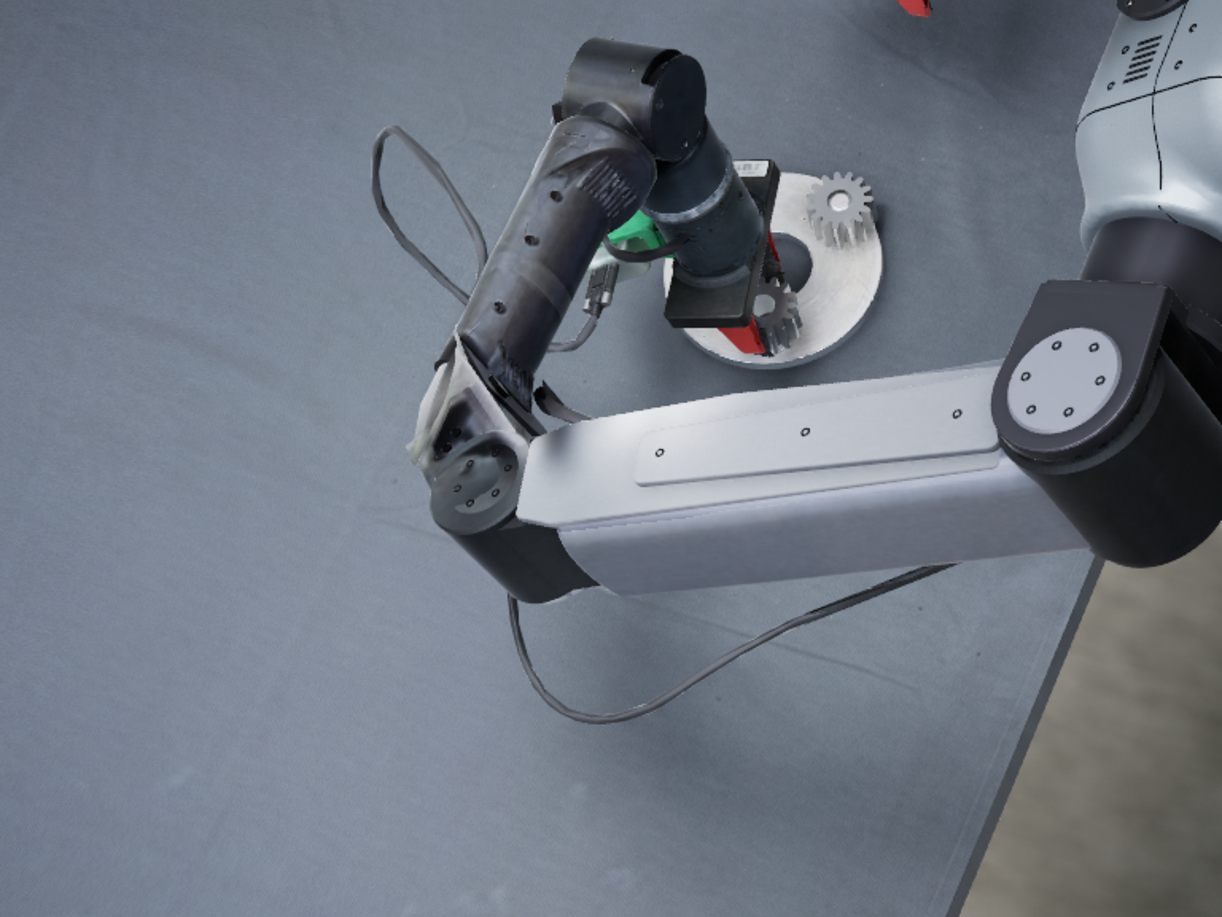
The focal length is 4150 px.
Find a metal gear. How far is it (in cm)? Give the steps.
Position in the image: (821, 212)
Edge pixels: (833, 179), (850, 246)
Apparent size = √((850 - 833)² + (246 - 179)²) = 69 px
Physical size ≈ 4.3 cm
Distance from the camera = focal length × physical size / apparent size = 4150 × 4.3 / 69 = 258.6 cm
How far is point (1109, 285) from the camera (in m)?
1.991
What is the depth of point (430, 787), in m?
2.469
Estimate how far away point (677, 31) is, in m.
2.691
